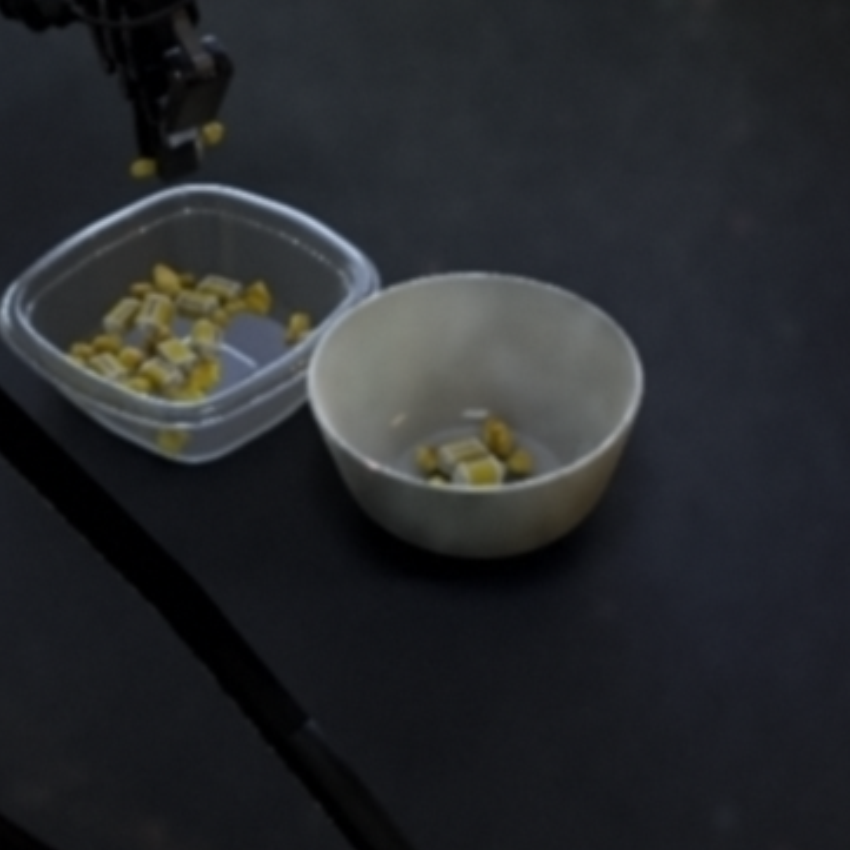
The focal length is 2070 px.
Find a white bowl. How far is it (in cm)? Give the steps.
Location: (552, 403)
Edge pixels: (315, 348), (614, 467)
Span in the image = √((614 − 315)² + (467 − 348)²) = 322 px
Physical span ≈ 16.0 cm
Depth = focal length × physical span ÷ span in the image = 2070 × 16.0 ÷ 322 = 102.9 cm
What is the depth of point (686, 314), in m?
1.151
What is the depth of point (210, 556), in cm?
100.9
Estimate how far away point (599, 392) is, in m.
1.036
